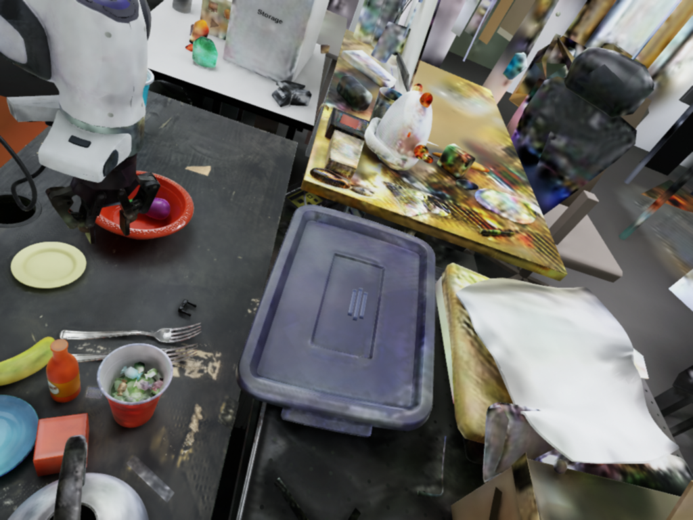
Question: Give me the depth of the dark plastic bin lid @ column 371, row 352. Measure in mm. Reply in plain English.
Answer: From the look of it, the dark plastic bin lid @ column 371, row 352 is 617 mm from the camera.

Question: Let me know the depth of the yellow plate @ column 58, row 267. Measure in mm. Reply in plain English.
Answer: The z-distance from the camera to the yellow plate @ column 58, row 267 is 668 mm.

Question: For a two-finger grasp, how wide is the white dome? Measure in mm. Reply in plain English.
Answer: The width of the white dome is 175 mm.

